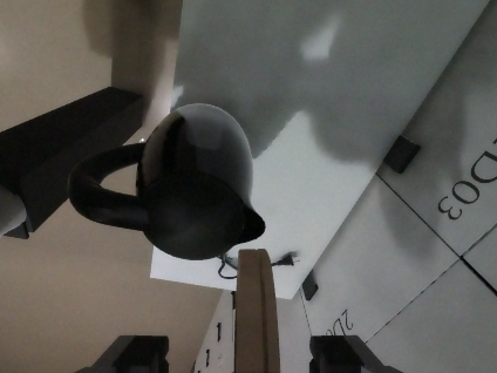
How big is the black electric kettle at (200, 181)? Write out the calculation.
Physical size ~ 17.7 cm
Endpoints: (112, 226), (251, 156)
Size in pixels = sqrt((251 - 112)**2 + (226 - 156)**2) = 156 px
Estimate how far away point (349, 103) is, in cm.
40.4
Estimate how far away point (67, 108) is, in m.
0.77
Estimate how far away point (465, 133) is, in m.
0.33
